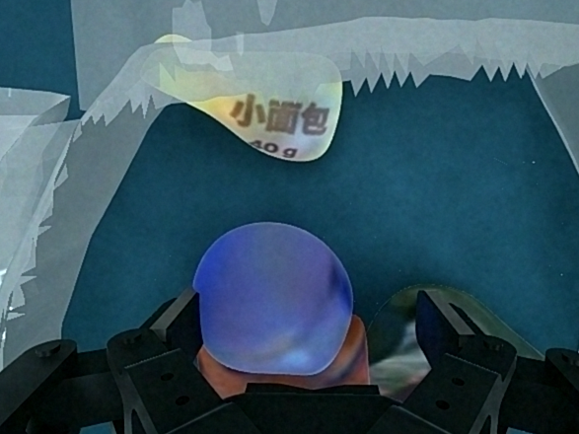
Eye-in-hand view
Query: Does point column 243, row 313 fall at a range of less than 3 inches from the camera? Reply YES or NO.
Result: NO.
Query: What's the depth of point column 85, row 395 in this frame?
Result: About 3.8 inches.
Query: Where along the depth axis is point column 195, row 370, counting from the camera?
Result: About 3.2 inches.
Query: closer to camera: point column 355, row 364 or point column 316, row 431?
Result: Point column 316, row 431.
